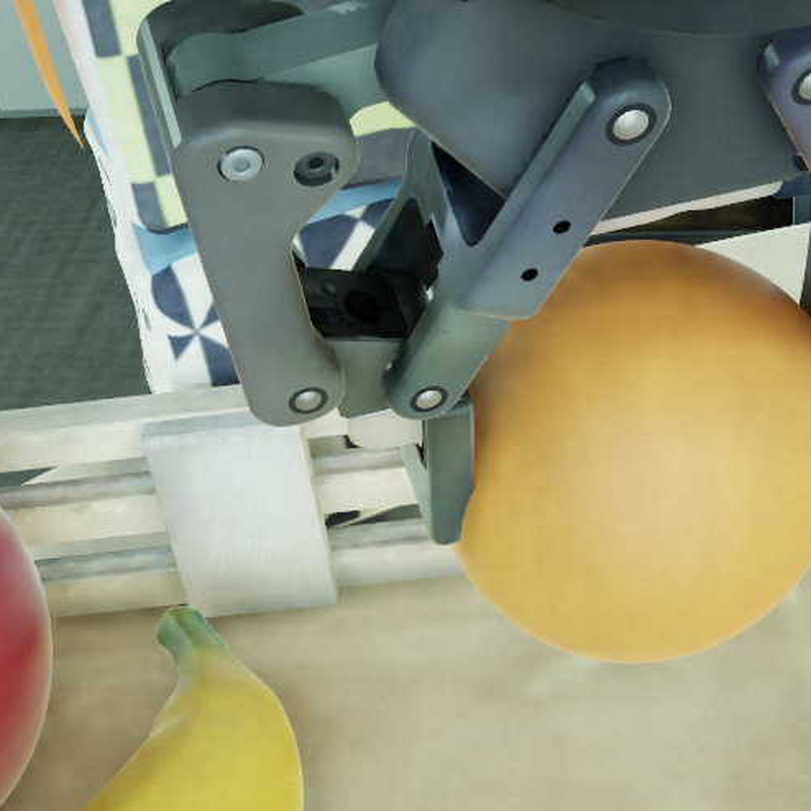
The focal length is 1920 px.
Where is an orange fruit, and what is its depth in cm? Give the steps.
Position in the image: (601, 447)
Endpoints: (532, 636), (769, 280)
Apparent size = √((769 − 532)² + (636 − 280)²) = 428 px
Real size ≈ 7.0 cm
Depth = focal length × real size / apparent size = 1920 × 7.0 / 428 = 31.4 cm
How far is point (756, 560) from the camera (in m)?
0.31
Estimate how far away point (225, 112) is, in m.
0.23
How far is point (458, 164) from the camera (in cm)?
27.7
